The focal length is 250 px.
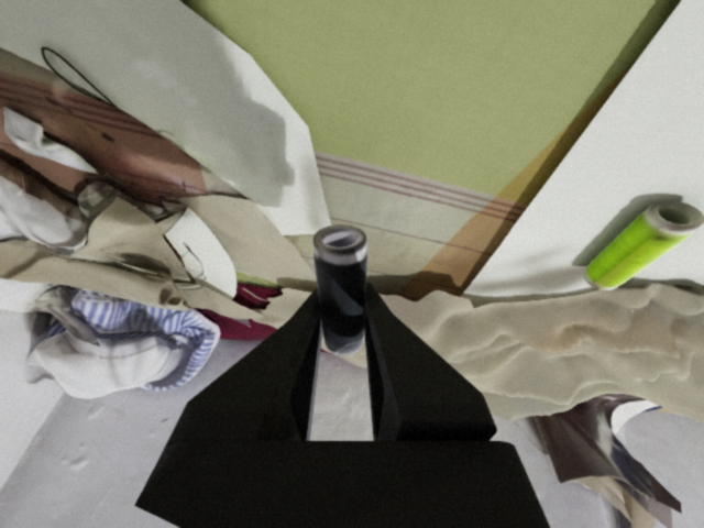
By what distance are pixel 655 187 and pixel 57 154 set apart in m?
0.32

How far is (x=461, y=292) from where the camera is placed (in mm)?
249

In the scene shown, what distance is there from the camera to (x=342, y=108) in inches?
4.63

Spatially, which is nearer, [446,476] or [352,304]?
[446,476]

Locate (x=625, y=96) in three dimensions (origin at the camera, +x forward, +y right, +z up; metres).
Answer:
(0.096, 0.103, 0.063)

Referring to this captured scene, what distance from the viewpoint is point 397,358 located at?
66 mm

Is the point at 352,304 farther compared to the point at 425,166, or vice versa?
the point at 425,166

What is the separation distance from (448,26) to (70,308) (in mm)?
431

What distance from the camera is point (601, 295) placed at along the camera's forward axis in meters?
0.21

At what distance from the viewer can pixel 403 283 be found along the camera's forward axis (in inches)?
9.77

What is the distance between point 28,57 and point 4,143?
8.8 centimetres

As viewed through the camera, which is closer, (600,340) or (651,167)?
(651,167)

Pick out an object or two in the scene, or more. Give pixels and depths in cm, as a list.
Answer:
- flat beige fabric scrap [267,250]: 22.3 cm
- crumpled cloth [118,364]: 26.5 cm
- crumpled beige fabric scrap [119,266]: 23.7 cm
- neon green thread spool [681,218]: 13.3 cm
- black thread spool [350,248]: 9.2 cm

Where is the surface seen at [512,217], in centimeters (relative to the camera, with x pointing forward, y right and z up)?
(16.1, 10.1, 3.0)

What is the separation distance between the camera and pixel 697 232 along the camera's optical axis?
150 millimetres

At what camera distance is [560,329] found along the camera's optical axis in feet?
0.77

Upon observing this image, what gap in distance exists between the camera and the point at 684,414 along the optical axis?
0.990 ft

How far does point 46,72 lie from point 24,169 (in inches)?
4.13
